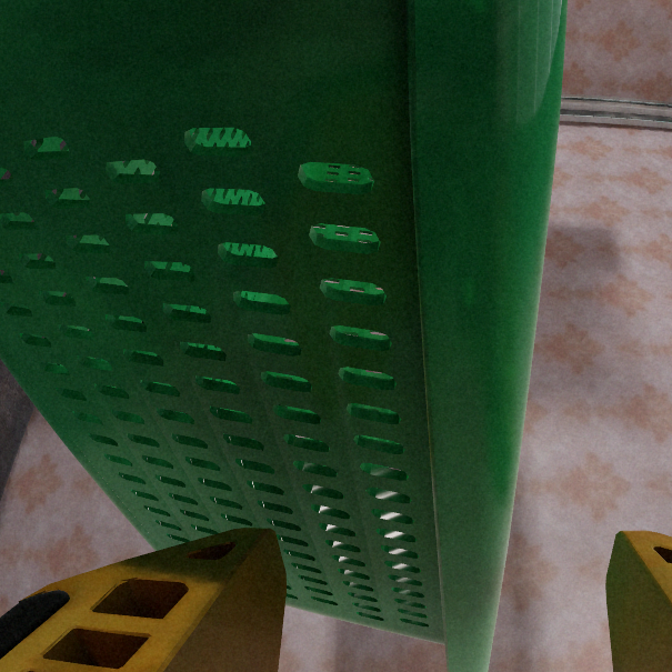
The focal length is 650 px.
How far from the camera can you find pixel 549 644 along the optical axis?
390 mm

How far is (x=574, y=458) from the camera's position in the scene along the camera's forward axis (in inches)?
19.16

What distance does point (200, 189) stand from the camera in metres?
0.07

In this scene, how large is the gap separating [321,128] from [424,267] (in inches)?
0.84

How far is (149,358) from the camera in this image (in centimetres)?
9.9

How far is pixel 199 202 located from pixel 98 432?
0.235 feet

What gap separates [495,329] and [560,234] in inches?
26.46

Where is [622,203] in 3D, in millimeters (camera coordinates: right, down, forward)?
(323, -164, 697)

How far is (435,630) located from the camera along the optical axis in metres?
0.15

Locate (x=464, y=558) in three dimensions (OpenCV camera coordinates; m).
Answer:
(0.016, 0.028, 0.077)

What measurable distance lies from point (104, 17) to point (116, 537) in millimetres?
517

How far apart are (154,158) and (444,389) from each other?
1.57 inches

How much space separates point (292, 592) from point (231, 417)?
0.08 m

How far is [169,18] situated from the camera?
0.182 feet

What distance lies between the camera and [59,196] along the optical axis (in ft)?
0.47

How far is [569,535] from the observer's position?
0.44 m

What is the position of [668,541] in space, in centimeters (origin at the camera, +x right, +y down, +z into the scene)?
(4.5, 2.8, 7.7)

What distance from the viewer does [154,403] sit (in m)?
0.11
